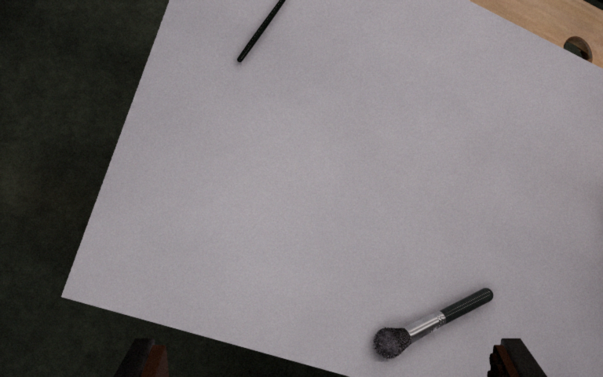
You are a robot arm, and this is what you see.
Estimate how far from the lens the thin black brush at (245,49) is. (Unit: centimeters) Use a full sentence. The thin black brush at (245,49) appears at a camera distance of 68.9 cm.
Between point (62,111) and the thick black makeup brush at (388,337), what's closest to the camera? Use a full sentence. For point (62,111) versus the thick black makeup brush at (388,337), closer to the camera is the thick black makeup brush at (388,337).
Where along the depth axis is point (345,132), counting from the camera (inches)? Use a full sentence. Relative to the camera, point (345,132) sits at a depth of 28.5 in.
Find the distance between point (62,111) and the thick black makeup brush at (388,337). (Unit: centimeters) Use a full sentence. The distance separating point (62,111) and the thick black makeup brush at (388,337) is roughly 89.6 cm.
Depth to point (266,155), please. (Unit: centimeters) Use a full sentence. From where the picture was taken, point (266,155) is about 68.9 cm away.
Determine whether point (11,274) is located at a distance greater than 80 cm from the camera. Yes.
